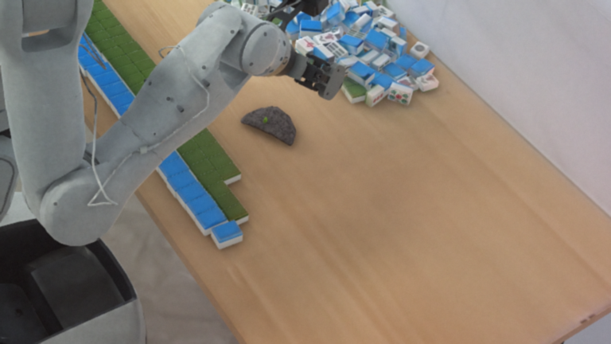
1. Which is closer to the camera if you compare the blue row tile at <219, 233> and the mahjong tile at <396, 94>?
the blue row tile
2. Who's farther from the camera here, the green tile at <200, 156> or pixel <146, 102>?
the green tile at <200, 156>
3. How much farther than pixel <74, 60> is pixel <235, 219> from the camera in feet?
1.3 ft
4. What's the extra depth of pixel <210, 232> beyond pixel <142, 106> in feet?
0.9 ft
5. Guess how far pixel <184, 181> is from the lens. Give it in feet.
4.9 ft
6. Give me the range from the camera to pixel <71, 340>. Give it in feet.
5.6 ft
7. Tell me how far it is between the green tile at <200, 156> and pixel <74, 60>. Give it in feet.
1.6 ft
